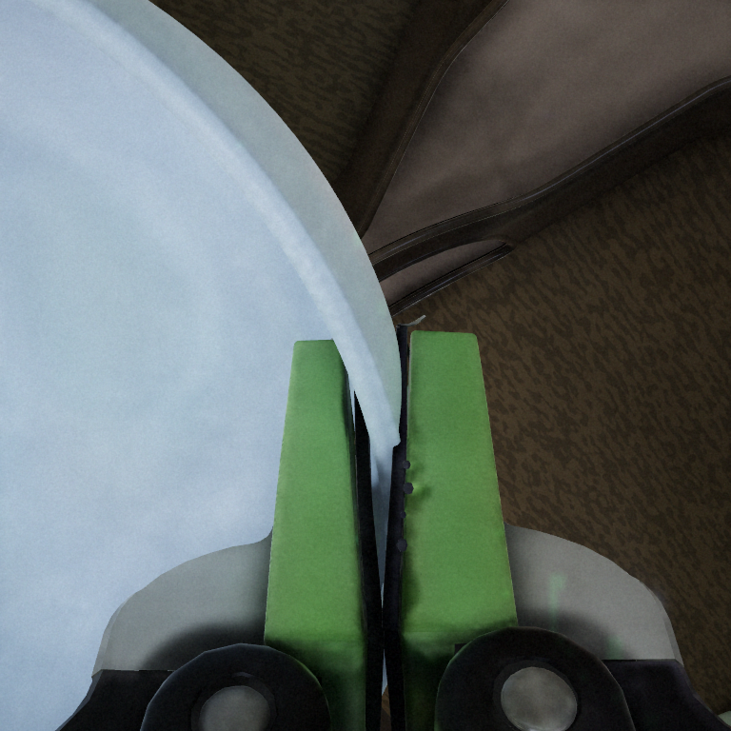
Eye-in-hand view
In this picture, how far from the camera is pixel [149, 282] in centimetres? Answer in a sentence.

The distance between the camera and pixel [149, 282] comes out to 13.1 cm.

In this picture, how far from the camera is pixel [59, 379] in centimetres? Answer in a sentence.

The distance between the camera and pixel [59, 379] comes out to 14.2 cm.

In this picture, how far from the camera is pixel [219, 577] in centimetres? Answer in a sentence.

The distance between the camera and pixel [219, 577] comes out to 6.9 cm.

